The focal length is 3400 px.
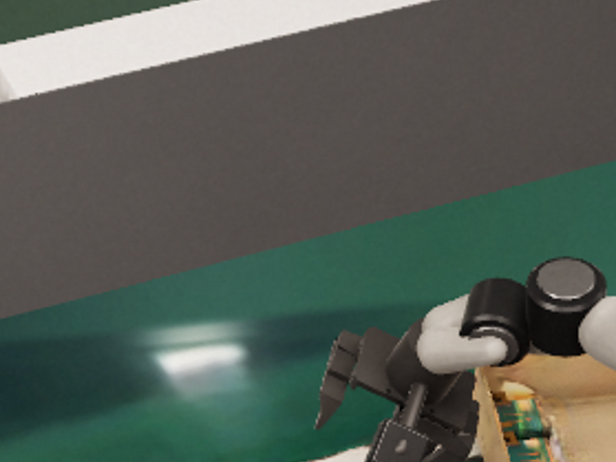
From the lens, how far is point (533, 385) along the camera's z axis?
3.15 meters

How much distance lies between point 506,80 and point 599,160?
0.13 meters

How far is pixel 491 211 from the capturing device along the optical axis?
340.8 cm

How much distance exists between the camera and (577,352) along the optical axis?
2.73 metres

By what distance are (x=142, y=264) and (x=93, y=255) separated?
0.04m

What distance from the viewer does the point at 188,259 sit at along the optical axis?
242.1 centimetres

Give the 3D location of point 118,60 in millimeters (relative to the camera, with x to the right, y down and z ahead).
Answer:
(-128, -115, 2299)

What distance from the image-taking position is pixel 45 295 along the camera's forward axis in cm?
238.4

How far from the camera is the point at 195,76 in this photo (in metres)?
2.31

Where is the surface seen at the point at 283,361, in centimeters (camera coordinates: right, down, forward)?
(-2.3, 12.4, 322.8)

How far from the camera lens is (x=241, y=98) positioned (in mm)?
2345

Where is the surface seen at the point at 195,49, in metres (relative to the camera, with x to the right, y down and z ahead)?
(-0.077, -0.123, 2.311)

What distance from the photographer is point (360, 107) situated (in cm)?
239.8

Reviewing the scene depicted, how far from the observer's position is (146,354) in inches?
127.03

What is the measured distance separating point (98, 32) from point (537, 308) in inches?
21.44
